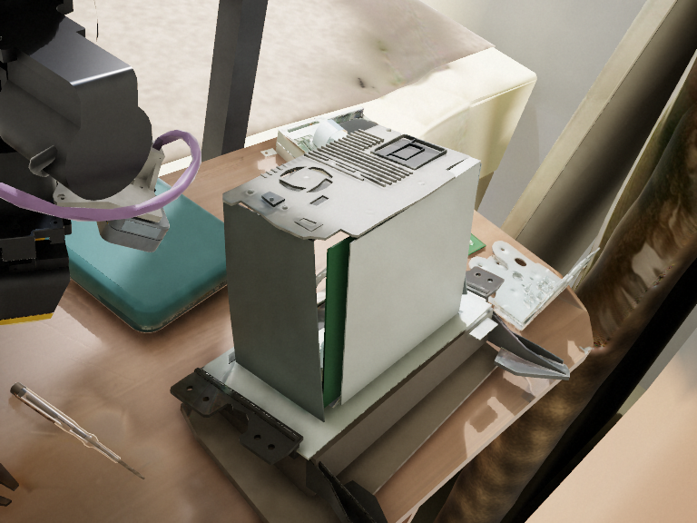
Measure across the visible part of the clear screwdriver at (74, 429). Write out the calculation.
True size ~ 12.7 cm
Edge pixels: (12, 385), (144, 479)
Apparent size = sqrt((144 - 12)**2 + (479 - 385)**2) = 162 px
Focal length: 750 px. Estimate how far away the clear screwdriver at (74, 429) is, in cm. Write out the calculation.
Depth = focal length * true size / apparent size = 750 * 12.7 / 162 = 58.8 cm
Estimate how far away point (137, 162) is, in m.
0.414
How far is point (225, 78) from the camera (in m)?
0.978
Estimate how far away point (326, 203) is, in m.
0.524
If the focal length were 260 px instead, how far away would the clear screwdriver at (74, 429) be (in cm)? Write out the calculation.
Depth = focal length * true size / apparent size = 260 * 12.7 / 162 = 20.4 cm
